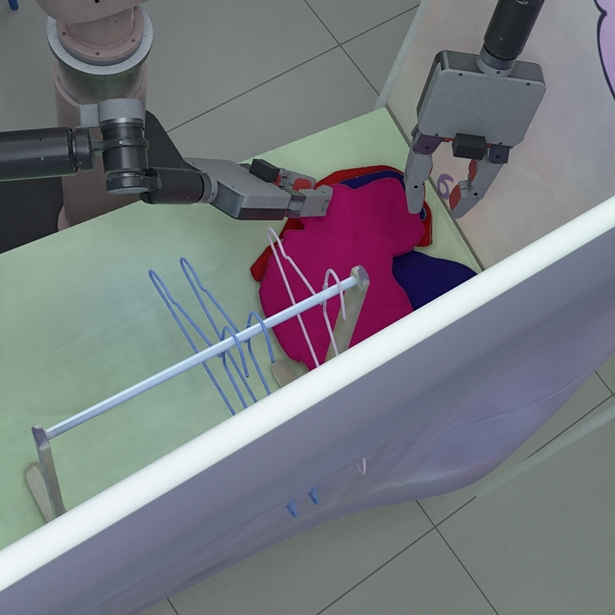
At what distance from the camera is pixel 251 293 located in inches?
68.75

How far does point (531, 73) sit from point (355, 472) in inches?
22.84

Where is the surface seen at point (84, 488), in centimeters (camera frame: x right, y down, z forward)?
(-34.0, 27.6, 157.8)

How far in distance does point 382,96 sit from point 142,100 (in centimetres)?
47.2

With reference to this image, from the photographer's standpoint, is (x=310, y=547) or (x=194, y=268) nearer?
(x=194, y=268)

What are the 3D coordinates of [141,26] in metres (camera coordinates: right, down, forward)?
(-0.261, -0.441, 1.622)

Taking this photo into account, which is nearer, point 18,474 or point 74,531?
point 74,531

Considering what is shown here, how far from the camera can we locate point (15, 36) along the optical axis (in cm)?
269.9

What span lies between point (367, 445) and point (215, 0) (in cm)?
193.3

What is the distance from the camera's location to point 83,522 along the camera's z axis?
1.932 ft

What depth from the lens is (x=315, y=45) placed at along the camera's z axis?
2.861m

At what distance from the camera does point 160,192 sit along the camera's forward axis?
1.423m

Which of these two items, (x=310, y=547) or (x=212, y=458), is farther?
(x=310, y=547)

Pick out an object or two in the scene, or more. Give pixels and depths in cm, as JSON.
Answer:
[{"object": "pink wire hanger", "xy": [286, 281], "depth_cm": 150.2}, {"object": "blue wire hanger", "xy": [194, 325], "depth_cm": 135.7}, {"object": "wooden drying rack", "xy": [49, 505], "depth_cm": 154.9}]

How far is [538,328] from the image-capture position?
1.153m

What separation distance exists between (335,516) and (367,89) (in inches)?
56.82

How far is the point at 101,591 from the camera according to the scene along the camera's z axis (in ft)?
3.444

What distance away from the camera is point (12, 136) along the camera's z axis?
137.5cm
